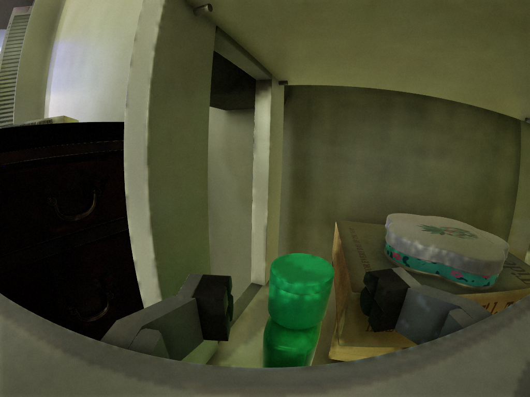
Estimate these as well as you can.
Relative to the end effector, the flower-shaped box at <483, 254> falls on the right.
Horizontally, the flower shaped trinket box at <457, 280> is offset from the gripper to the right.
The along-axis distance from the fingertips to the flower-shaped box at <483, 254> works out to 1.4 cm.
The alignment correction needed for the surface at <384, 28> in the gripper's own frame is 5.1 cm right and 12.1 cm up.
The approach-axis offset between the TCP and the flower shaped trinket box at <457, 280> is 1.4 cm.
